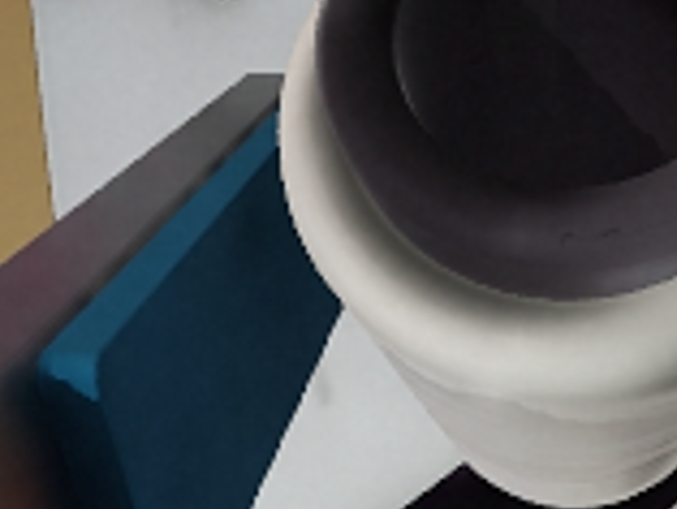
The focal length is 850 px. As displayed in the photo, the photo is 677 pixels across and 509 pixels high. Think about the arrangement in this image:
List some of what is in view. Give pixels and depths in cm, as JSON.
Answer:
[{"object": "white thread cone", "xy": [498, 109], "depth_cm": 8.3}]

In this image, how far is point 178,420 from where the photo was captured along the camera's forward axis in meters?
0.055

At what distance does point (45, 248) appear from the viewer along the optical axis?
0.186ft

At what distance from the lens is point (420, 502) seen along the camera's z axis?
270 mm

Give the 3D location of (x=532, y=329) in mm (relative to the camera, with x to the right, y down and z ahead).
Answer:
(13, 5, 53)

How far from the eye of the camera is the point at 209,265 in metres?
0.058

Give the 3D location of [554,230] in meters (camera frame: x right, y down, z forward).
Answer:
(0.012, -0.001, 0.046)

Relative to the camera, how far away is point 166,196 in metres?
0.062

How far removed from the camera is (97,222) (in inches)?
2.34

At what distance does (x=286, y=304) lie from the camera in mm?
72

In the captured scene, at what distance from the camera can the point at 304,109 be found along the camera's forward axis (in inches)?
2.48
